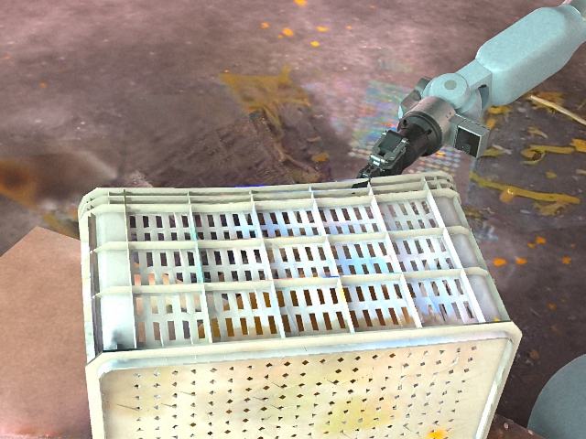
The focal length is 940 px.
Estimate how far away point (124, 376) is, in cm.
106.6
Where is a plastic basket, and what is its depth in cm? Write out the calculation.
Location: (112, 297)
Opposite edges: (84, 322), (502, 302)
Apparent size = √((502 - 84)² + (322 - 302)²) = 418 px
Real size ≈ 50.3 cm
Distance from the camera = focal length × real size / apparent size = 940 × 50.3 / 418 = 113.1 cm
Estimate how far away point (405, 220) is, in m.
1.255
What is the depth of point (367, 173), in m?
1.297
